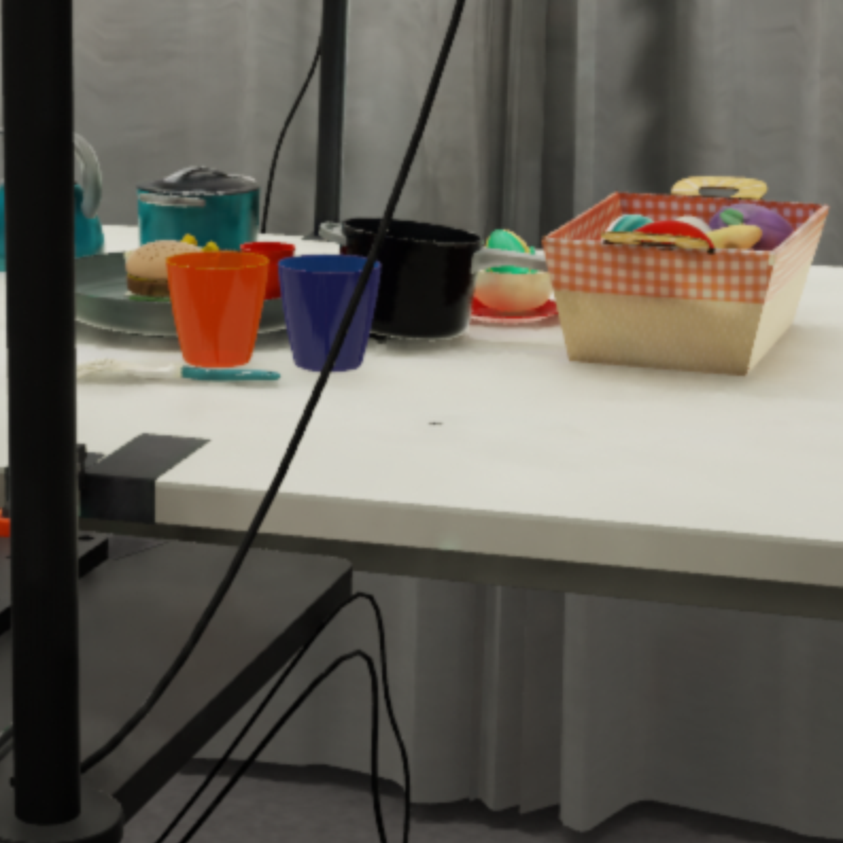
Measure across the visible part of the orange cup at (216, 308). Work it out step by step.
Physical size ~ 6.6 cm
Endpoints: (172, 308), (261, 308)
Size in the image = 261 - 172 = 89 px
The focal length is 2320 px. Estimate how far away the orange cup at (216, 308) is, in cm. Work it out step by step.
Distance from the camera = focal length * physical size / size in the image = 2320 * 6.6 / 89 = 172.0 cm
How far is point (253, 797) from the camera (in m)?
2.891
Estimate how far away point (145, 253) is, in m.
1.840
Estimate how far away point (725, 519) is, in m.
1.362
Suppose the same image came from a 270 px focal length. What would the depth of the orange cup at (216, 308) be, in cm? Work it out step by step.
Distance from the camera = focal length * physical size / size in the image = 270 * 6.6 / 89 = 20.0 cm
